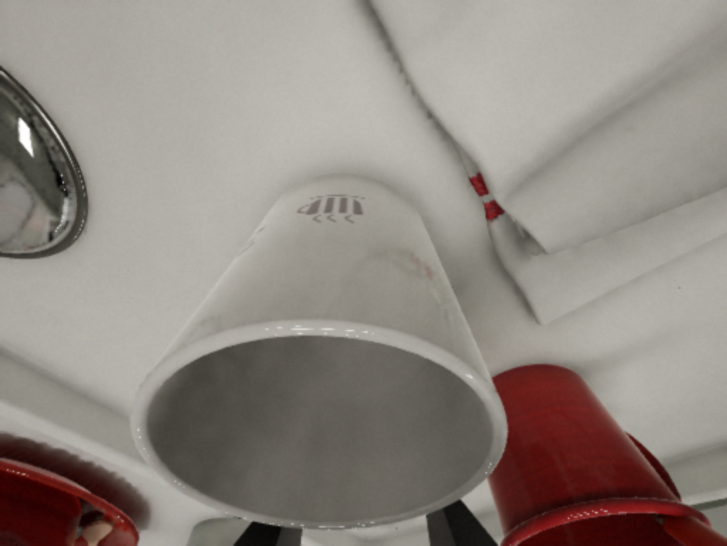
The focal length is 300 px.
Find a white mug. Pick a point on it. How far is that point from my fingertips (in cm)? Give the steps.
Where the fingertips would meet: at (364, 452), depth ≈ 13.6 cm
White mug: at (332, 349), depth ≈ 14.3 cm
Forward = object depth − fingertip depth = 14.3 − 13.6 = 0.7 cm
Right of the fingertips ≈ -1.5 cm
Down from the fingertips ≈ -4.5 cm
Distance = √(forward² + right² + down²) = √(0.7² + (-1.5)² + (-4.5)²) = 4.8 cm
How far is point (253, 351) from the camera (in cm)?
11.4
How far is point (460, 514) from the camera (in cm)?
9.9
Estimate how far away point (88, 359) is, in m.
0.186
